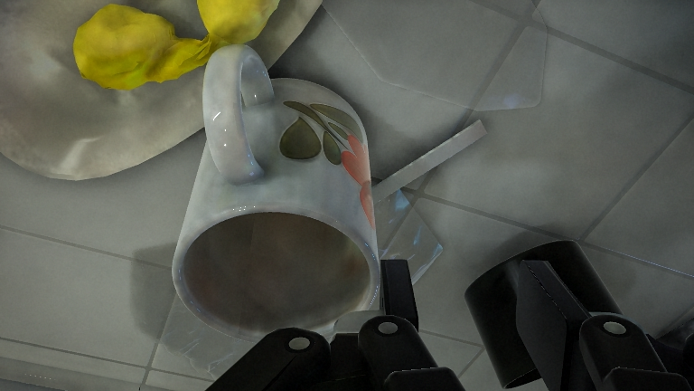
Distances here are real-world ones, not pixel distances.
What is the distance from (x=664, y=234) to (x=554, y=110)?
0.415 feet

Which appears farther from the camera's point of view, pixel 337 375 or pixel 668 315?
pixel 668 315

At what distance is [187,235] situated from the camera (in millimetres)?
224

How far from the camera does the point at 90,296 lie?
39.1 cm

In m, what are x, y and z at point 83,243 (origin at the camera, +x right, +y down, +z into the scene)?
(-0.159, 0.029, 0.361)

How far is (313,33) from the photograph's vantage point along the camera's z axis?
279 mm

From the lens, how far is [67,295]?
390mm

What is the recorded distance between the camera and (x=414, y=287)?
0.393 meters

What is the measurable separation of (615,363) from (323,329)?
0.550ft

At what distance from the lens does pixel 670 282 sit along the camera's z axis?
15.64 inches

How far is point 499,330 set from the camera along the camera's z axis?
0.323 metres

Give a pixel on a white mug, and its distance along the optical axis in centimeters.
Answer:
(306, 187), 22.6 centimeters

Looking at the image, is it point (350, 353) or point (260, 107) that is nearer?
point (350, 353)

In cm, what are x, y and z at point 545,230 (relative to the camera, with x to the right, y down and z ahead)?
(12.1, 2.1, 36.4)

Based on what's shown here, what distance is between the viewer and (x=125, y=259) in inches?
14.59

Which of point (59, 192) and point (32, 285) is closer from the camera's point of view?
point (59, 192)

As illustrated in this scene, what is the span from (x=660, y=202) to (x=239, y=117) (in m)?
0.264

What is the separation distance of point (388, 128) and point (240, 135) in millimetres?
117
